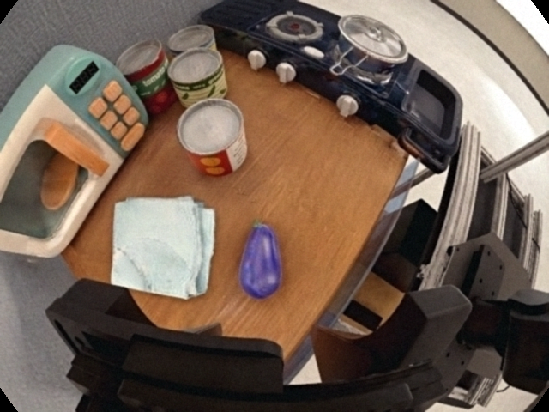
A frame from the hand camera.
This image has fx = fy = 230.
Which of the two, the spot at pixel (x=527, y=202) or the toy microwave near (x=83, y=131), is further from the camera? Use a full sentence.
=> Given the spot at pixel (x=527, y=202) and the toy microwave near (x=83, y=131), the farther one from the lens is the spot at pixel (x=527, y=202).
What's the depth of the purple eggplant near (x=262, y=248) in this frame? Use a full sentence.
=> Seen from the camera, the purple eggplant near (x=262, y=248) lies at a depth of 196 millimetres.
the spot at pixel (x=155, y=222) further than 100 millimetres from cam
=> Yep
